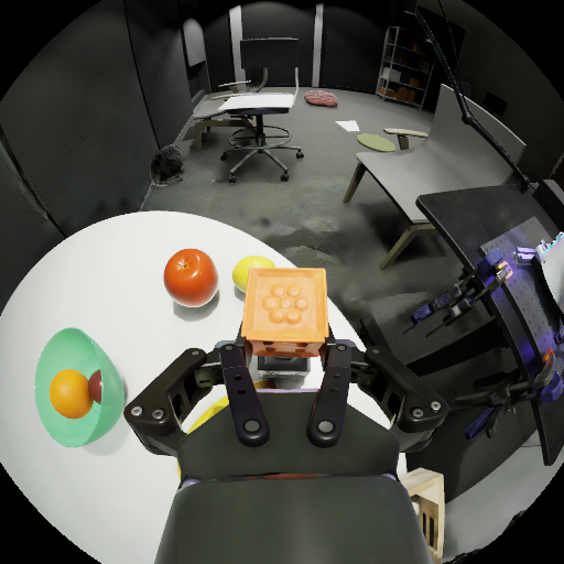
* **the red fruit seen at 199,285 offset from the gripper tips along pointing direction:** 0.098 m.
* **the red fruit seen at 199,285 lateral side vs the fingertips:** Left.
